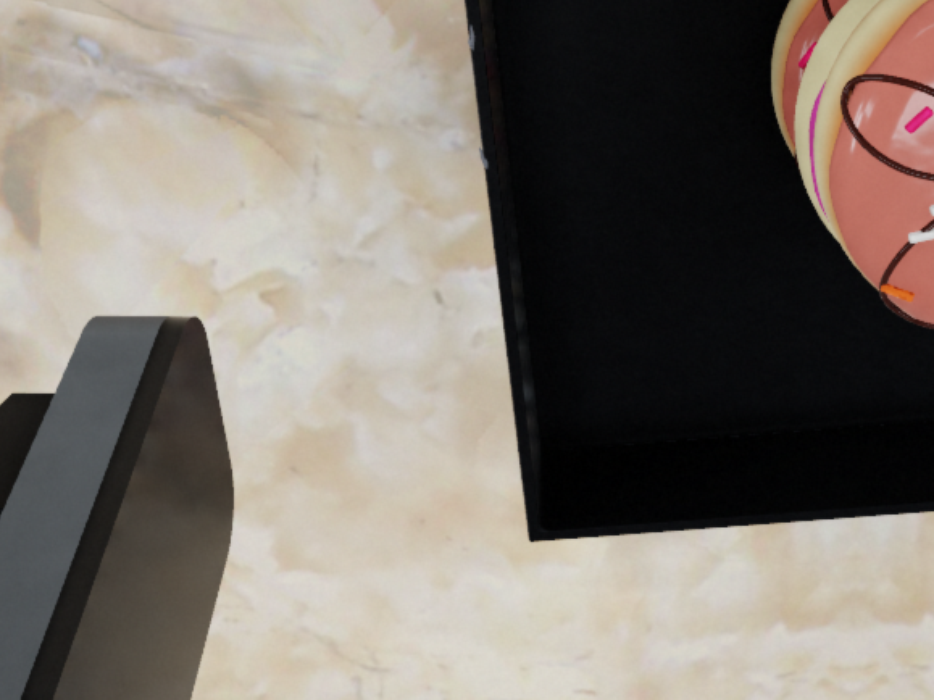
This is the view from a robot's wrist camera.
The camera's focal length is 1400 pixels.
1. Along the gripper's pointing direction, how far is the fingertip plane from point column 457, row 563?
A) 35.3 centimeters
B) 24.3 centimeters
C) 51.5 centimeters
B)
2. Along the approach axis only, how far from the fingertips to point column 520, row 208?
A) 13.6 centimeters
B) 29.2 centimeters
A)
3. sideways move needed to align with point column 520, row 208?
1.2 centimeters to the left
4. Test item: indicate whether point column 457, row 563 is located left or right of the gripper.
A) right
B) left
B)
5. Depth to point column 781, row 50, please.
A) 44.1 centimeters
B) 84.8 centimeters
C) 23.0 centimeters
C)
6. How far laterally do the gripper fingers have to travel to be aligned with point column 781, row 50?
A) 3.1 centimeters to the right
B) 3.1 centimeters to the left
A)
